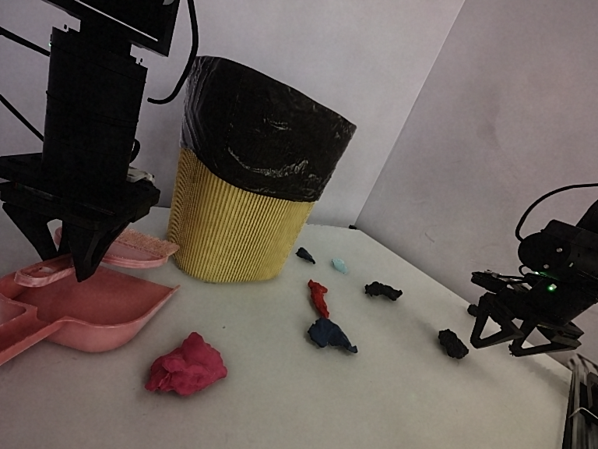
Input: Quick one: depth of the red scrap at (321, 305)? No need to be exact. Tell me briefly.
Output: The red scrap at (321, 305) sits about 44 cm away.
Input: What distance separates point (29, 273) from the camera? No need to be exact. Tell me briefly.
Output: The depth is 21 cm.
Input: What's the 3D distance point (239, 181) to the yellow trash bin at (212, 213)? No need to be exact. Tell me briefly.
Output: They're about 6 cm apart.
